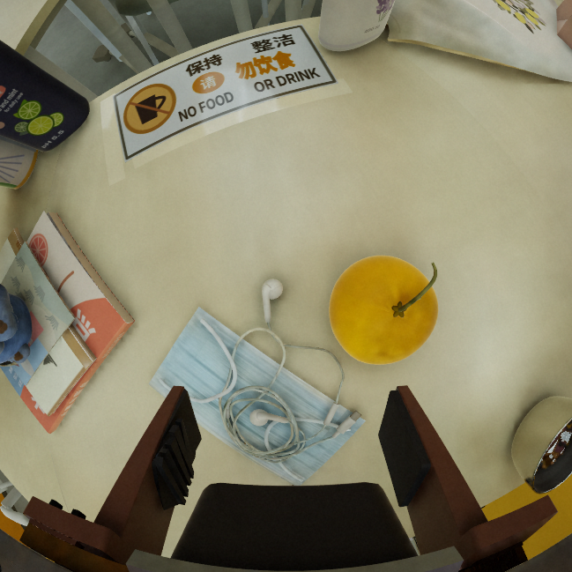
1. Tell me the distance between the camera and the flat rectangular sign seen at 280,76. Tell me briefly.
8.3 inches from the camera.
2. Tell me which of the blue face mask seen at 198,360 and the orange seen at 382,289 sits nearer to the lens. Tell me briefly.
The orange is closer to the camera.
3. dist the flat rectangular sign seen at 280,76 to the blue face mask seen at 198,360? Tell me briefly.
It comes to 10.2 inches.
